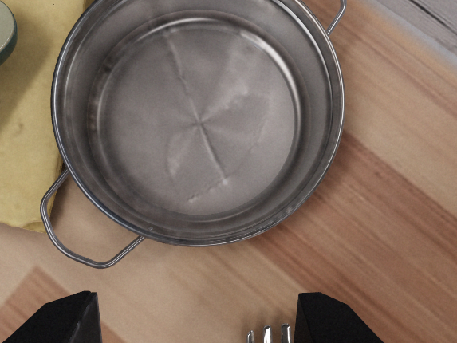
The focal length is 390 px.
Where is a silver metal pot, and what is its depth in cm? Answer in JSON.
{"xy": [144, 112], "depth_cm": 16.1}
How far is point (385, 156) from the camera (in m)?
0.16
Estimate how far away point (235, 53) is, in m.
0.16
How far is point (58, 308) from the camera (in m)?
0.09
